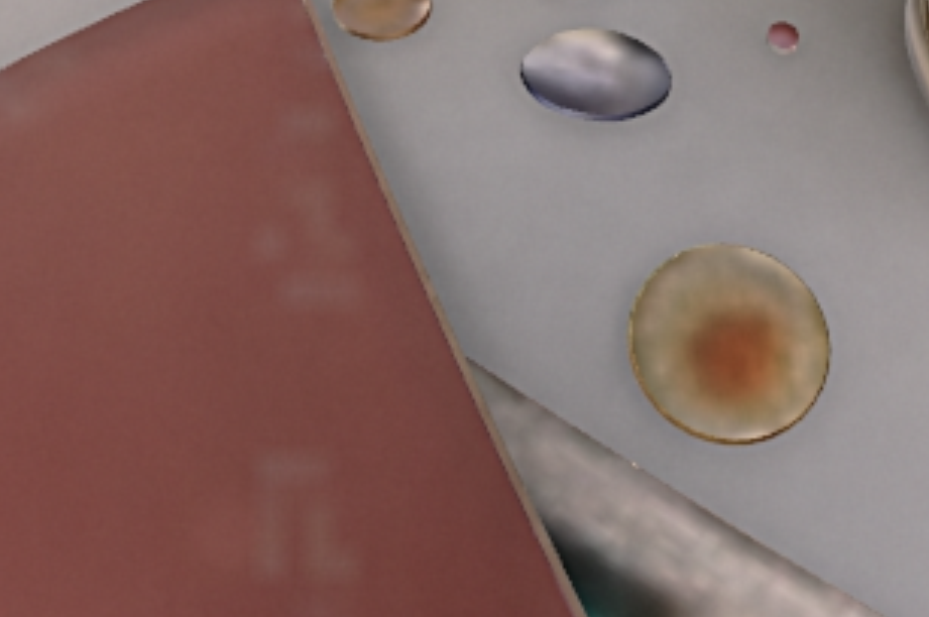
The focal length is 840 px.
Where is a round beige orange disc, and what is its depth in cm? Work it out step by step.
Location: (709, 322)
Endpoints: (654, 269), (801, 417)
Size in pixels = √((801 − 654)² + (417 − 269)²) = 209 px
True size ≈ 4.6 cm
Distance = focal length × true size / size in pixels = 840 × 4.6 / 209 = 18.5 cm
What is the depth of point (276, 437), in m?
0.156
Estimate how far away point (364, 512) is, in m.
0.149
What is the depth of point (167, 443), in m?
0.156
